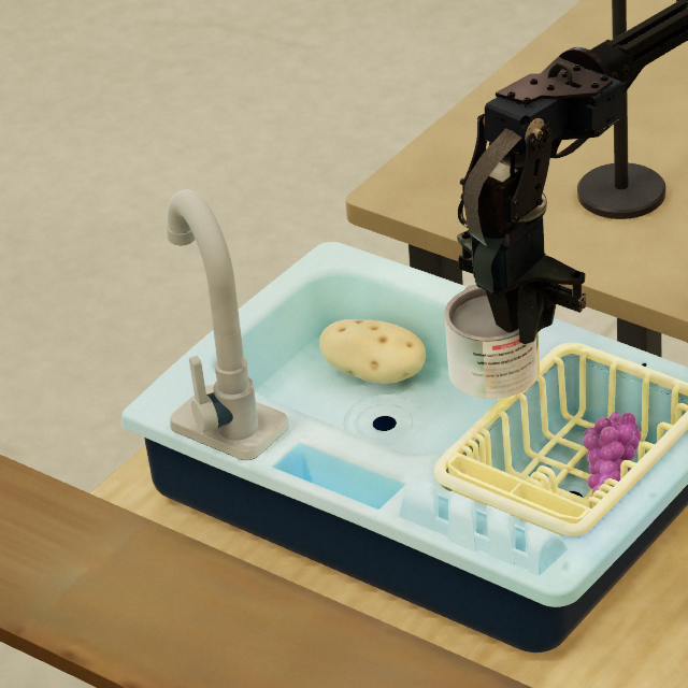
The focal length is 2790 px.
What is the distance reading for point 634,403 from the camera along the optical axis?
2.038 m

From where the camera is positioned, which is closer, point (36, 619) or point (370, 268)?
point (36, 619)

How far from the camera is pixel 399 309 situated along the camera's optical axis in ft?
7.039

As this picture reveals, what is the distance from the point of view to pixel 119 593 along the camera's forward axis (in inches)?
73.19

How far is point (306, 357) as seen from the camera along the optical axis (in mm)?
2169

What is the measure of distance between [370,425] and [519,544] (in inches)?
9.69

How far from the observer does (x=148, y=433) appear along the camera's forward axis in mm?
2023

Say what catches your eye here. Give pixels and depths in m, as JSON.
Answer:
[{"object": "can", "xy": [470, 372], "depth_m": 1.959}, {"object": "yellow dish rack", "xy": [476, 474], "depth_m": 1.955}, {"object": "gray faucet", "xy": [274, 420], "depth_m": 2.001}]

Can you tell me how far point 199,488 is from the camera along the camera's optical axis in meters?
2.034

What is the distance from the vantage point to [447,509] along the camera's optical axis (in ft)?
6.309

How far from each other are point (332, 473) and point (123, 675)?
26.5 cm

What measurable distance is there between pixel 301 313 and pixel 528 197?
0.350 meters

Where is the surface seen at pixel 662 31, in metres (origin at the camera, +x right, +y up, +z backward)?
(0.220, 0.215, -1.926)

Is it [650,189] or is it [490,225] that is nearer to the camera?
[490,225]

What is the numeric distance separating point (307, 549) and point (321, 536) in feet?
0.079

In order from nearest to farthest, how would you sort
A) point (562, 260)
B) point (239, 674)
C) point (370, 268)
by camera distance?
point (239, 674)
point (370, 268)
point (562, 260)

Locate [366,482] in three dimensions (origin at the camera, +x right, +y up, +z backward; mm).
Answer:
(16, -98, -1973)

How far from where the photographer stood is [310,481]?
2.010 metres
